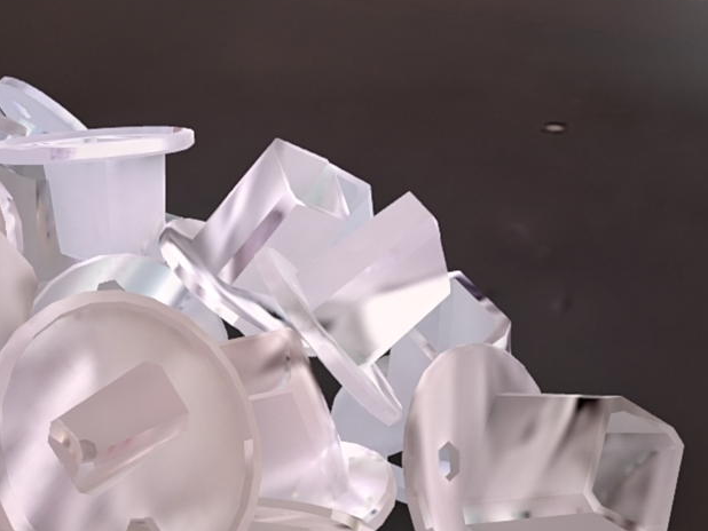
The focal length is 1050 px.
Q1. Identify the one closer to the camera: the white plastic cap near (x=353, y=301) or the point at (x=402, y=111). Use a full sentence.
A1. Comparing how far the white plastic cap near (x=353, y=301) and the point at (x=402, y=111) are from the camera, the nearer is the white plastic cap near (x=353, y=301).

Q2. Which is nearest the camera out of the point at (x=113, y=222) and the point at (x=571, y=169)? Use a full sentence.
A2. Checking the point at (x=113, y=222) against the point at (x=571, y=169), the one with less depth is the point at (x=113, y=222).

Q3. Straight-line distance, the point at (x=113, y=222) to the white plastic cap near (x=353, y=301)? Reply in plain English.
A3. Straight-line distance, the point at (x=113, y=222) to the white plastic cap near (x=353, y=301): 4.4cm.

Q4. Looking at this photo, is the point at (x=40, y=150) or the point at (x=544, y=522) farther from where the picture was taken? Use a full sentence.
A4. Of the point at (x=40, y=150) and the point at (x=544, y=522), the more remote from the camera is the point at (x=40, y=150).

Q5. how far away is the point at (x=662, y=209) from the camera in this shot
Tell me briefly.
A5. The camera depth at the point at (x=662, y=209) is 21.8cm.

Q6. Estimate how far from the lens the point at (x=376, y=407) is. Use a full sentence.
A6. Judging by eye, the point at (x=376, y=407) is 14.9cm from the camera.

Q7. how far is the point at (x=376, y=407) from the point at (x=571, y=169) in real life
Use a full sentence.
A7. The actual distance between the point at (x=571, y=169) and the point at (x=376, y=407) is close to 10.1cm.

